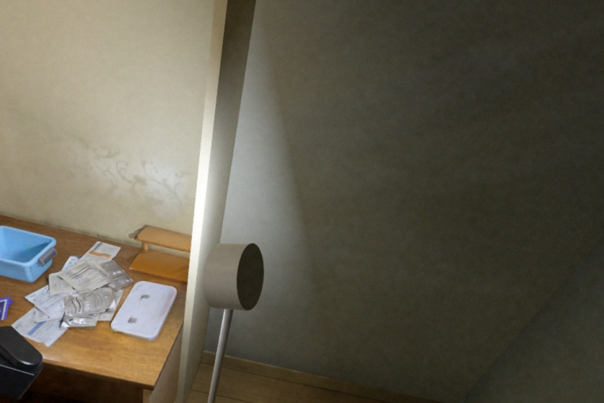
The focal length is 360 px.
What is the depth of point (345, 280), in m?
1.770
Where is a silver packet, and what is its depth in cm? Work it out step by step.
Position in the image: (86, 275)
Edges: (75, 289), (93, 267)
Size in pixels = √((93 − 75)² + (289 − 267)²) = 28 px
Physical size ≈ 11.9 cm
Depth = focal length × physical size ÷ size in pixels = 360 × 11.9 ÷ 28 = 153.0 cm
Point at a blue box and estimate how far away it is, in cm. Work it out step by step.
Position in the image: (25, 248)
Edges: (5, 276), (17, 229)
Size in pixels = √((17 − 5)² + (276 − 229)²) = 49 px
Physical size ≈ 18.9 cm
Depth = focal length × physical size ÷ size in pixels = 360 × 18.9 ÷ 49 = 138.9 cm
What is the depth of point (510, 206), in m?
1.493
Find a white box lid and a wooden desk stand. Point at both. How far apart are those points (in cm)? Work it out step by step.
White box lid: at (143, 296), depth ≈ 150.1 cm
Wooden desk stand: at (147, 256), depth ≈ 169.2 cm
Gap across the image ≈ 14.9 cm
Depth gap = 169.2 − 150.1 = 19.1 cm
Distance = √(gap across the image² + depth gap²) = √(14.9² + 19.1²) = 24.2 cm
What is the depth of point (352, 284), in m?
1.782
